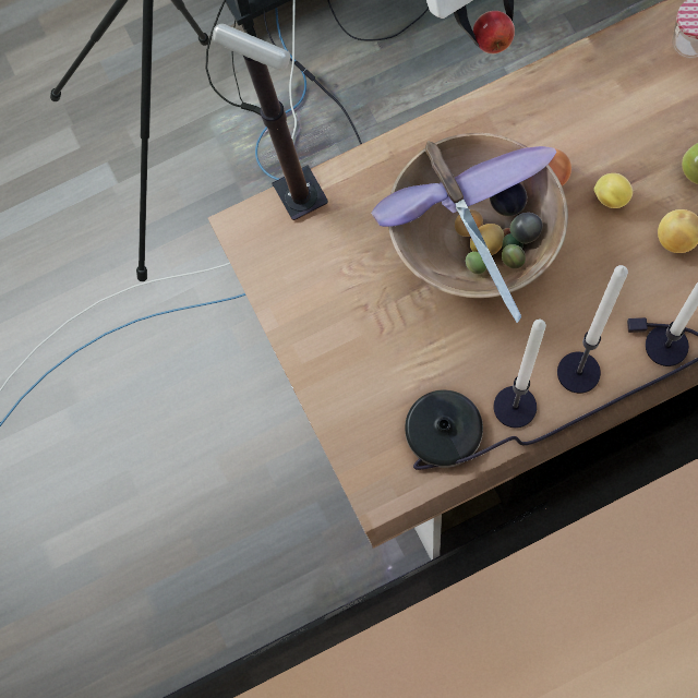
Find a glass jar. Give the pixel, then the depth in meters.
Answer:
(683, 41), 2.545 meters

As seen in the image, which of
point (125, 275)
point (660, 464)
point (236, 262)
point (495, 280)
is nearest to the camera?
point (495, 280)

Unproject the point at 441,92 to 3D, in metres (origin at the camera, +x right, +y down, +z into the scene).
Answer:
(0.249, -0.695, 3.623)

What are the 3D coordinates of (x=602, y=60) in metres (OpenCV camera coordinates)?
(0.494, -0.562, 2.605)

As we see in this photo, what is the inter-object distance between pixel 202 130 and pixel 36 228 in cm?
51.7

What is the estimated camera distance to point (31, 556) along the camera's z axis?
10.872 feet

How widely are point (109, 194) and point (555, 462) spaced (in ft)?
4.737

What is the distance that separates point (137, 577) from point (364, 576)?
1.827ft

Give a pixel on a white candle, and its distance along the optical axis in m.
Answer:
[527, 363], 2.124 m

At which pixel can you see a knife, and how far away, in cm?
(471,225), 238.7 cm

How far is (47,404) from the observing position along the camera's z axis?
3.429m

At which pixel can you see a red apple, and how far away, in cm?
(500,27), 252.0 cm

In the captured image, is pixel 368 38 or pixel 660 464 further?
pixel 368 38

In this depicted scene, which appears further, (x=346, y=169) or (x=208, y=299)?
(x=208, y=299)

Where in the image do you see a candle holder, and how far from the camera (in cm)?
(581, 364), 236.5 cm

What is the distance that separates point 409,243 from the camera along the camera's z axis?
2446mm

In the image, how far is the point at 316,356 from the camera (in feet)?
8.086

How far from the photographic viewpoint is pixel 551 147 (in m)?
2.435

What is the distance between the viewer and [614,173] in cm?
247.0

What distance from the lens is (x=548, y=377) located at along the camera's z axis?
7.964 ft

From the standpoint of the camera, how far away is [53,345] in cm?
347.5

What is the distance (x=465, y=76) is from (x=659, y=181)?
1.215 metres
